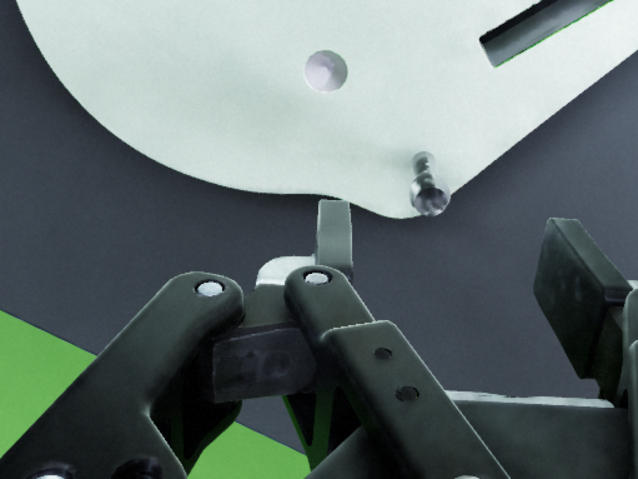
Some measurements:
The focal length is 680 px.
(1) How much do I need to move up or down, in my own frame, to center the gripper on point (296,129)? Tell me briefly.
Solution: 1.3 centimetres up in the wrist view.
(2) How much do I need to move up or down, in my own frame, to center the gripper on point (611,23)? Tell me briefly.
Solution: 4.7 centimetres up in the wrist view.
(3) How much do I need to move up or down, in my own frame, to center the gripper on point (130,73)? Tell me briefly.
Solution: 3.1 centimetres up in the wrist view.
